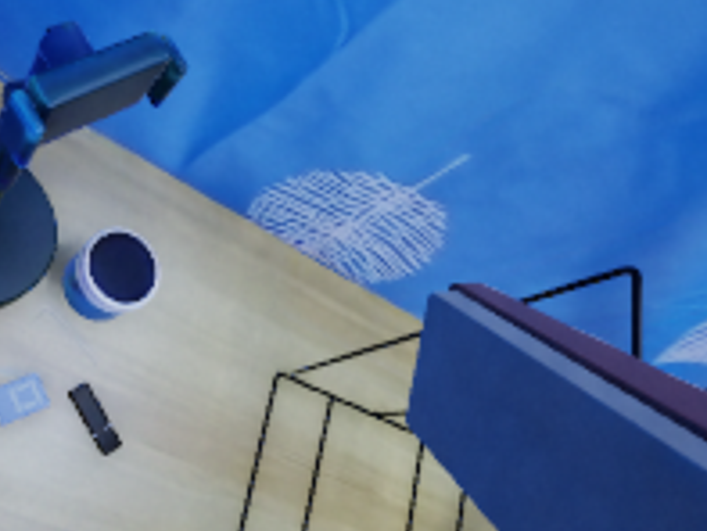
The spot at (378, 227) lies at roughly 584mm from the camera.
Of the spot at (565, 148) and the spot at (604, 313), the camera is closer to the spot at (565, 148).
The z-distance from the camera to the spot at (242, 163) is 516mm.
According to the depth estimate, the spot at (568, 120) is 473mm from the camera.
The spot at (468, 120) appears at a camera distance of 475mm.
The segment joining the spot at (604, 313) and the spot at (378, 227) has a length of 218mm.
